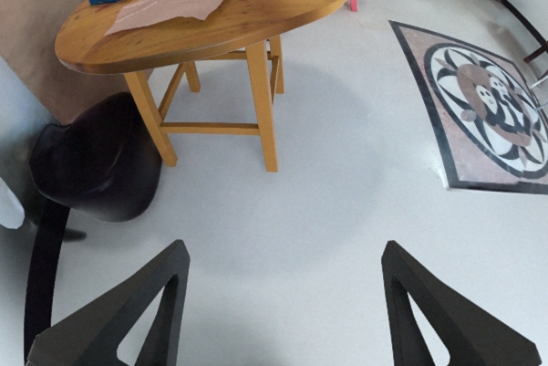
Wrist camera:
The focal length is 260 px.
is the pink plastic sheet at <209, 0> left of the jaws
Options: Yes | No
Yes
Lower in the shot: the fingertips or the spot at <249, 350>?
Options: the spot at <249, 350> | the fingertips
the spot at <249, 350>
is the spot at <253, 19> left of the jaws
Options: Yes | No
Yes
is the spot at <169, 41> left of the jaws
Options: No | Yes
Yes
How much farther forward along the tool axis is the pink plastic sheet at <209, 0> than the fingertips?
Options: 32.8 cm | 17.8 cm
32.8 cm
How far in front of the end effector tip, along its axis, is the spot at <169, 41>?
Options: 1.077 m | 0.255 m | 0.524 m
0.255 m
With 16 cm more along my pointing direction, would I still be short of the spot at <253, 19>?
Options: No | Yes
Yes
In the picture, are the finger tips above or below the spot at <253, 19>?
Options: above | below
below
